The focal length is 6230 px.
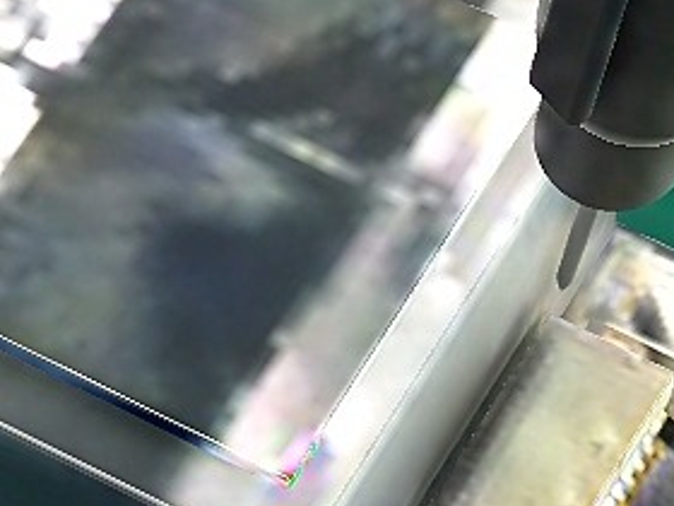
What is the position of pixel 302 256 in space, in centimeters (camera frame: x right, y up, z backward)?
(-0.6, -0.1, -106.9)

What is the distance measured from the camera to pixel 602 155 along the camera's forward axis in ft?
3.304

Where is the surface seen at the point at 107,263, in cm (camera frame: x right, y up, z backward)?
(-3.9, -0.2, -106.6)

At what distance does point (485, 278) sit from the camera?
3.521 ft

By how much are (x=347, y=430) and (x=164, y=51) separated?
0.081 m

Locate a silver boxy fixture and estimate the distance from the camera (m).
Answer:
(143,208), 1.072 m

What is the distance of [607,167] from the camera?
39.79 inches

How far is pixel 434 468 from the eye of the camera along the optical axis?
3.623 ft

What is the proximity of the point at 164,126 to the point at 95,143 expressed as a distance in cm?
1.3

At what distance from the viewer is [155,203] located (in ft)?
3.521

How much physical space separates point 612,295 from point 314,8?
0.302ft

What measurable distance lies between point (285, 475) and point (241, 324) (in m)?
0.031

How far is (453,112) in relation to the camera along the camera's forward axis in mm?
1086

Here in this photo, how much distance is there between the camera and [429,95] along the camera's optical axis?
1088 mm

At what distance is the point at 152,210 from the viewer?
1.072 meters
